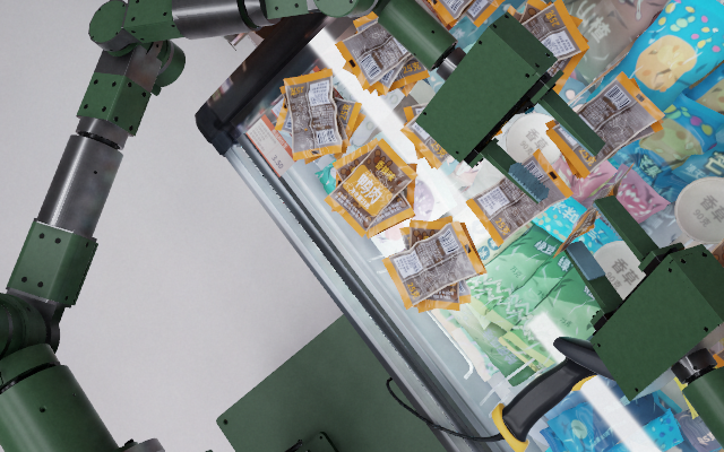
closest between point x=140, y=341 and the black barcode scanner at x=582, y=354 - the black barcode scanner at x=582, y=354
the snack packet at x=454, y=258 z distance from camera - 0.890 m
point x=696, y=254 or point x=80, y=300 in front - point x=696, y=254
